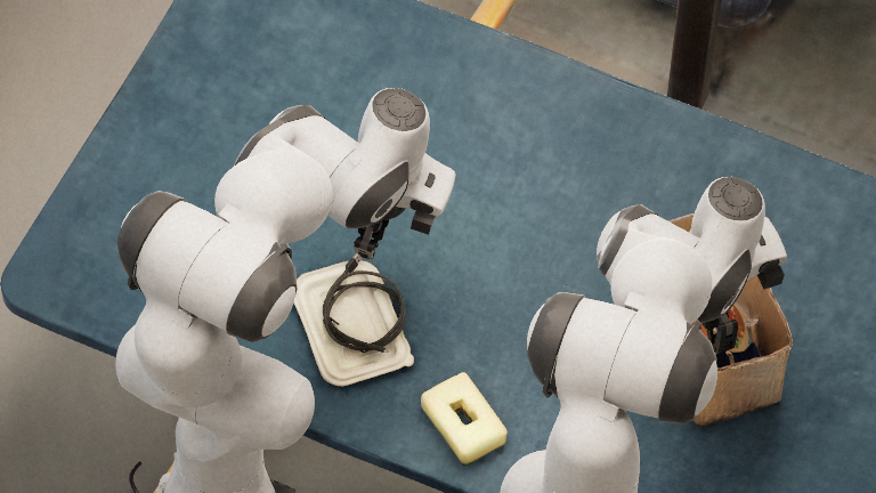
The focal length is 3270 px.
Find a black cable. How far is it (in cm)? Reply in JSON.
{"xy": [332, 333], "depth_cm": 446.1}
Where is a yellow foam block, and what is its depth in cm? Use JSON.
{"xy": [462, 396], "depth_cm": 439.4}
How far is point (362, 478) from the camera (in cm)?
520.7
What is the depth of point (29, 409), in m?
5.262
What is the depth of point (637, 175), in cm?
462.7
